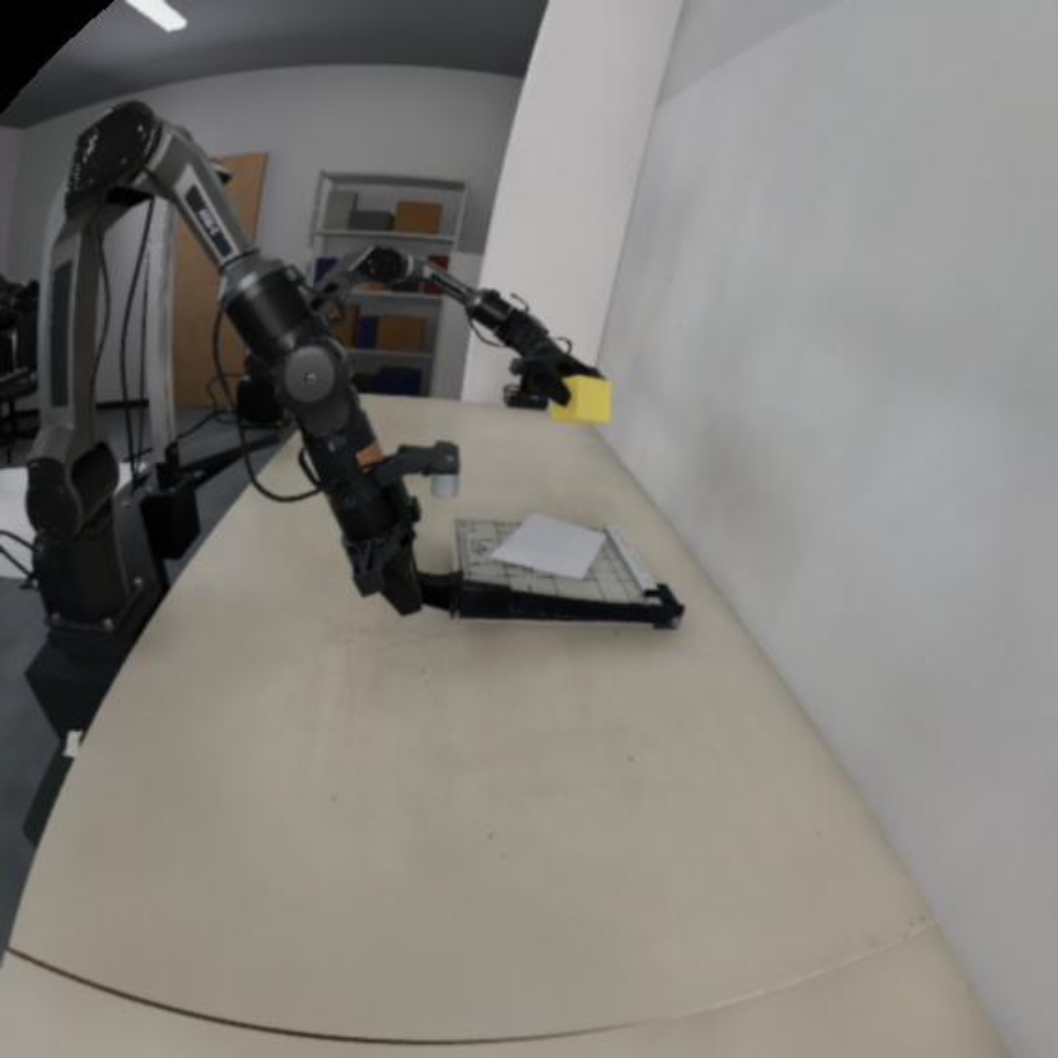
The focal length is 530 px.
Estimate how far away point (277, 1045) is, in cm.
17.3
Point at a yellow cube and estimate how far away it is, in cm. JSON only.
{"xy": [590, 398], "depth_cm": 68.9}
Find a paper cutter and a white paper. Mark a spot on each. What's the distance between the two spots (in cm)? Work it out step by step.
Paper cutter: at (605, 581), depth ~ 59.2 cm
White paper: at (530, 543), depth ~ 62.3 cm
Offset in the image plane ~ 9.9 cm
Depth offset = 62.3 - 59.2 = 3.1 cm
Distance = sqrt(offset in the image plane**2 + depth offset**2) = sqrt(9.9**2 + 3.1**2) = 10.4 cm
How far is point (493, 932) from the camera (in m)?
0.274
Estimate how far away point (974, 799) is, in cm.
31.0
